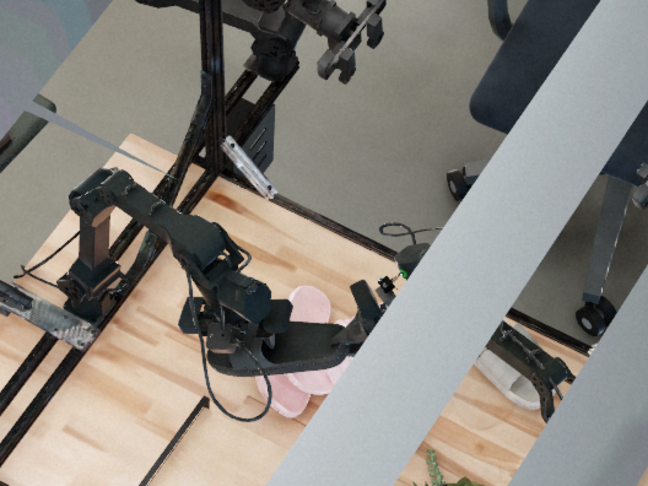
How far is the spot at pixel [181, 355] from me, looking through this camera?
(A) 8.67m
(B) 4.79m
B
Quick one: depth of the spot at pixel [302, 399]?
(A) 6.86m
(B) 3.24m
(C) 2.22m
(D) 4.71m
D
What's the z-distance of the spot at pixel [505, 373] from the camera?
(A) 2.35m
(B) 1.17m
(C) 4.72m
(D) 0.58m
C
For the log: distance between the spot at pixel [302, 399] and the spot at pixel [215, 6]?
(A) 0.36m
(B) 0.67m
B
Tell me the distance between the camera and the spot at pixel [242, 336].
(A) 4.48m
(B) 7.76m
A
